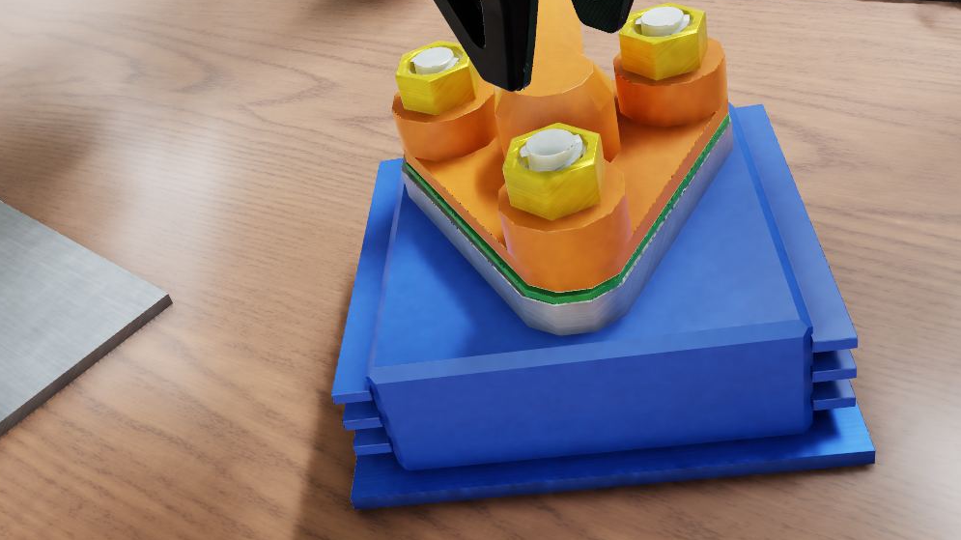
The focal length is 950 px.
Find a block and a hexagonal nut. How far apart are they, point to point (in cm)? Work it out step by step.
Block: pixel (697, 318), depth ≈ 31.5 cm
Hexagonal nut: pixel (534, 191), depth ≈ 30.0 cm
Gap in the image plane ≈ 6.9 cm
Depth gap = 31.5 − 30.0 = 1.5 cm
Distance = √(gap in the image plane² + depth gap²) = √(6.9² + 1.5²) = 7.1 cm
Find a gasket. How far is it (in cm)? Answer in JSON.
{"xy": [587, 296], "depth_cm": 31.1}
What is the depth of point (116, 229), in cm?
55.0
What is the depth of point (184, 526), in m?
0.365
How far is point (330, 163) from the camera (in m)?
0.559
